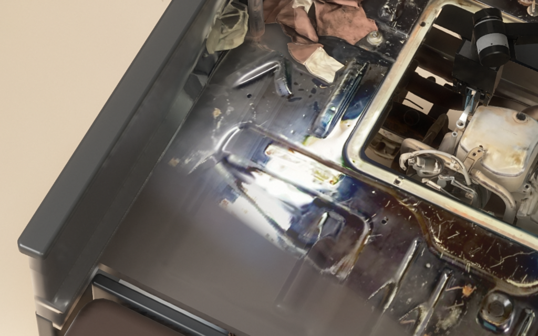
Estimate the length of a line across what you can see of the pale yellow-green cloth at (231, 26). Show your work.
Physical size ≈ 11.3 cm
Edge pixels: (220, 50), (242, 3)
Apparent size = √((242 − 220)² + (50 − 3)²) = 52 px
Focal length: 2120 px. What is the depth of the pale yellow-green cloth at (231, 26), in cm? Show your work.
Depth = focal length × physical size / apparent size = 2120 × 11.3 / 52 = 460.7 cm
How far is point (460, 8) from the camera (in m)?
4.741
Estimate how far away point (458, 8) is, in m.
4.744
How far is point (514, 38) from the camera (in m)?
4.112
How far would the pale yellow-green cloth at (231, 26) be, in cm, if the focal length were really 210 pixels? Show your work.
Depth = focal length × physical size / apparent size = 210 × 11.3 / 52 = 45.6 cm
